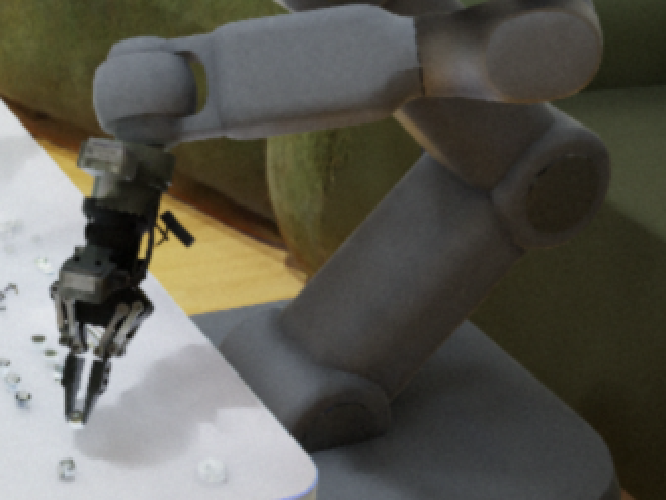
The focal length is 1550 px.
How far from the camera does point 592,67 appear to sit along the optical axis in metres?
1.330

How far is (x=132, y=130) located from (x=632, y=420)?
41.23 inches

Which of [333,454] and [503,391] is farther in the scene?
[503,391]

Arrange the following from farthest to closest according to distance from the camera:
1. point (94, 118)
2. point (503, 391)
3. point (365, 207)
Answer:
point (94, 118)
point (365, 207)
point (503, 391)

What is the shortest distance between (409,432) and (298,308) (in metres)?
0.198

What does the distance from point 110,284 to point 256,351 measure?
536mm

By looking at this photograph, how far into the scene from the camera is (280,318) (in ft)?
6.148

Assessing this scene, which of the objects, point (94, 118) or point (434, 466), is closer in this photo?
point (434, 466)

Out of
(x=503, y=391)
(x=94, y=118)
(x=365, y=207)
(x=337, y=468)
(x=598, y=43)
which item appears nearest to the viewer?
(x=598, y=43)

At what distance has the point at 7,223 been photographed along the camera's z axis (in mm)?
1766

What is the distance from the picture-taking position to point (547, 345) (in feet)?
7.606

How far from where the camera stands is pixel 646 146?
7.555 feet

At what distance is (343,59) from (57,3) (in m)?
1.704

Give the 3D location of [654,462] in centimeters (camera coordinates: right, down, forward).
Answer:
(43.8, 29.0, 213.7)

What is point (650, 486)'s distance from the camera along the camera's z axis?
7.057 ft

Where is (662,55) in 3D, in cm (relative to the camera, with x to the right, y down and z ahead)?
(52.4, -30.8, 251.9)

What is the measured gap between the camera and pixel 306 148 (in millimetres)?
2515

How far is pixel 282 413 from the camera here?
176.7 centimetres

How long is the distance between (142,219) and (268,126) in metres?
0.139

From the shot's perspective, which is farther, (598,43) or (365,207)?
(365,207)

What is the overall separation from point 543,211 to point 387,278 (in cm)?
19.3

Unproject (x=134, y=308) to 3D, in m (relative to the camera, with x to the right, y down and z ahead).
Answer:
(-0.176, 0.052, 1.370)

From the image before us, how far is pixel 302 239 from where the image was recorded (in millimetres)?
2634
